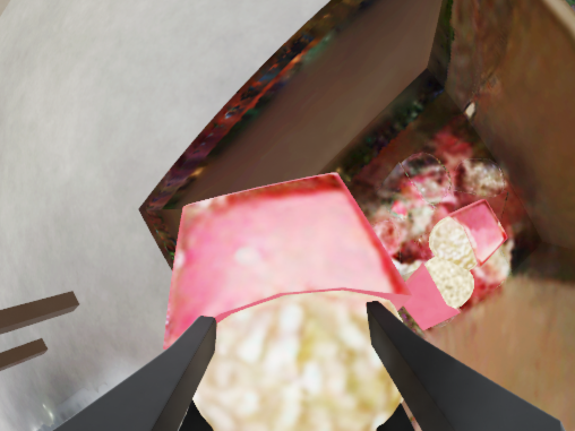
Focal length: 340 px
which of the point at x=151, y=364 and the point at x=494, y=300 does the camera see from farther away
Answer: the point at x=494, y=300
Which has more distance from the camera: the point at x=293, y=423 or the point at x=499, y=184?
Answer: the point at x=499, y=184
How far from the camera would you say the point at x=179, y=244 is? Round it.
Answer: 11 cm
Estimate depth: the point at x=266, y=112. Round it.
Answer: 21 cm
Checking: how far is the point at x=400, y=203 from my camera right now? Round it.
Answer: 42 cm
